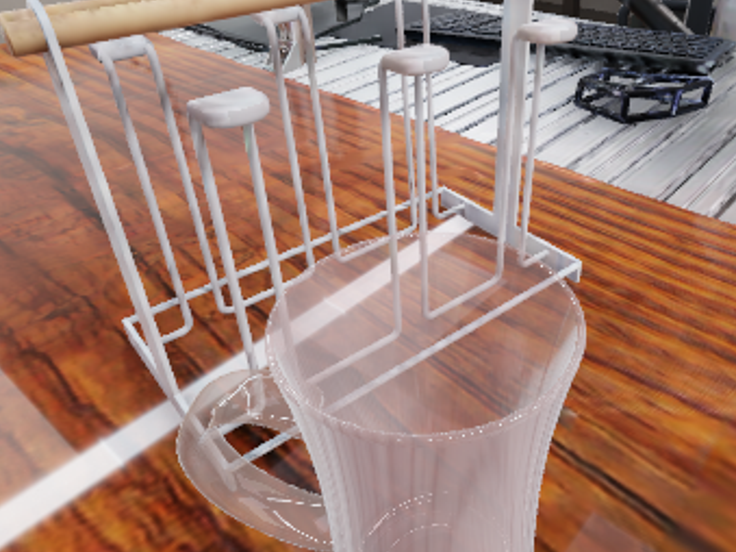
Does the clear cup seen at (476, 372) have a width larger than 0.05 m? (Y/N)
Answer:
Y
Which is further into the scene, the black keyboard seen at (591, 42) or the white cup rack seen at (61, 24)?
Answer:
black keyboard
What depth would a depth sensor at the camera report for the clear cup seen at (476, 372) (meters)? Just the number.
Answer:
0.224
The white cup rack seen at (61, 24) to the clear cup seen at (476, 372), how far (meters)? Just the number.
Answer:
0.183
